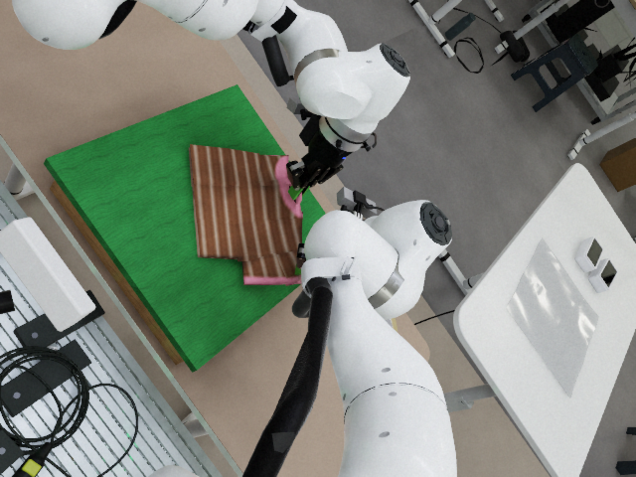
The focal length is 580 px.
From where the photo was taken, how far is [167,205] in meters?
1.069

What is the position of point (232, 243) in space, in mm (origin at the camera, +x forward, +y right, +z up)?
(1106, -165, -10)

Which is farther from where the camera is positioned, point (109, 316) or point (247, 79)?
point (247, 79)

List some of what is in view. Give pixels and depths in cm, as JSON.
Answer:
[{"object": "small white box", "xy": [606, 273], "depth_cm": 220.7}, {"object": "grey rectangular sheet", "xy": [551, 309], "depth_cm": 195.9}, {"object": "white table", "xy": [578, 195], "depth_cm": 241.8}, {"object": "board", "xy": [138, 213], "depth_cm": 102.8}]

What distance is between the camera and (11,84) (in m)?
1.081

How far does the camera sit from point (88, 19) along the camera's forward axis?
63.9 centimetres

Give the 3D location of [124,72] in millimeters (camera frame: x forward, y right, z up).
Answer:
(1241, -417, 359)

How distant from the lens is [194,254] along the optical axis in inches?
41.89

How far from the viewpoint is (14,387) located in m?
1.004

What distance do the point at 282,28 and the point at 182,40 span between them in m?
0.564

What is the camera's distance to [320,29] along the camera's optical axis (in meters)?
0.907

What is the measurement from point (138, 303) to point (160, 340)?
0.080m

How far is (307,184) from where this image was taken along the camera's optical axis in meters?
1.124

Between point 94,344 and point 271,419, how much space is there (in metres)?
0.769

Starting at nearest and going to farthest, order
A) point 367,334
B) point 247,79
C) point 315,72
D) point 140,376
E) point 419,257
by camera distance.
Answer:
point 367,334 < point 419,257 < point 315,72 < point 140,376 < point 247,79

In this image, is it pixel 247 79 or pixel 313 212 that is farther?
pixel 247 79

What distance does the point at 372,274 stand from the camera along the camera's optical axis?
77.2cm

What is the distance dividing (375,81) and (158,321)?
53.7 centimetres
